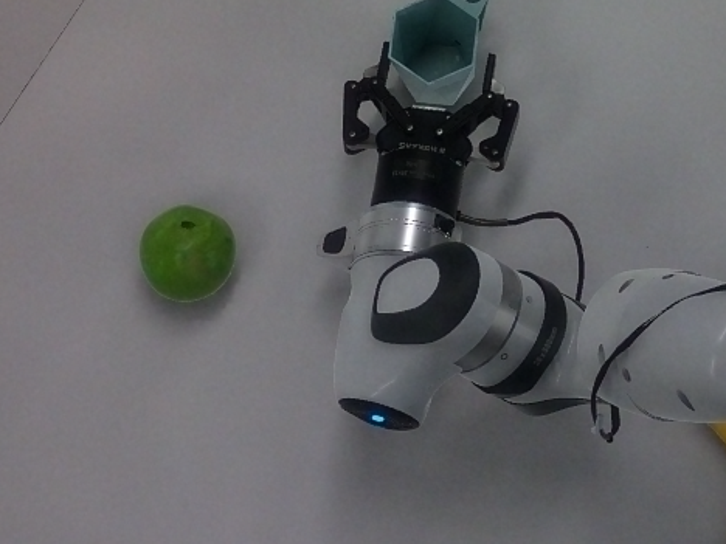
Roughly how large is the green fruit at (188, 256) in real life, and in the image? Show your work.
Real size ~ 8.4 cm
Opposite edges: (188, 204), (188, 301)
Apparent size = 301 - 204 = 97 px
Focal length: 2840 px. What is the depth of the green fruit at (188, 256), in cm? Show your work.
Distance = focal length * real size / apparent size = 2840 * 8.4 / 97 = 245.9 cm
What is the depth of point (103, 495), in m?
2.45
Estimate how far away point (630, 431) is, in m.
2.46
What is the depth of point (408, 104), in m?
2.56
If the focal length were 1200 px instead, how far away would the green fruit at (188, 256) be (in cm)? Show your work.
Distance = focal length * real size / apparent size = 1200 * 8.4 / 97 = 103.9 cm
